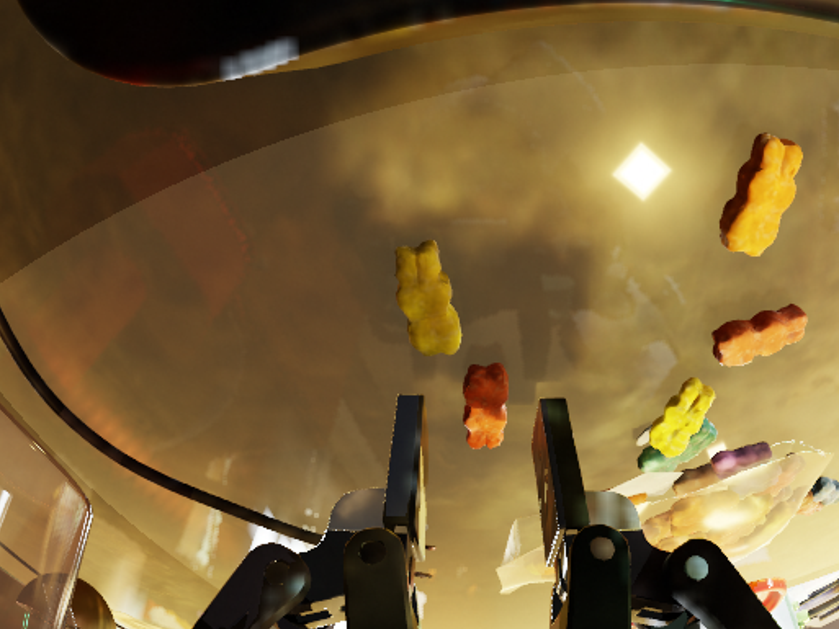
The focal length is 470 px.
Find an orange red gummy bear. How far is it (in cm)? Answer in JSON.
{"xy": [486, 405], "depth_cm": 12.6}
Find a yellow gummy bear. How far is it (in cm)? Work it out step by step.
Pixel: (434, 325)
Endpoints: (399, 307), (451, 294)
Size in the image = √((451 − 399)² + (307 − 294)²) = 54 px
Physical size ≈ 1.2 cm
Distance = focal length × physical size ÷ size in the image = 470 × 1.2 ÷ 54 = 10.4 cm
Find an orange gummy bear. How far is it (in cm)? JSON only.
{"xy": [784, 332], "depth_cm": 10.8}
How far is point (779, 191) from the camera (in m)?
0.082
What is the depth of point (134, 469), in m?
0.161
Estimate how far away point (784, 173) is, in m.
0.080
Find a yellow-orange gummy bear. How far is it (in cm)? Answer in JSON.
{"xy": [744, 218], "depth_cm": 8.8}
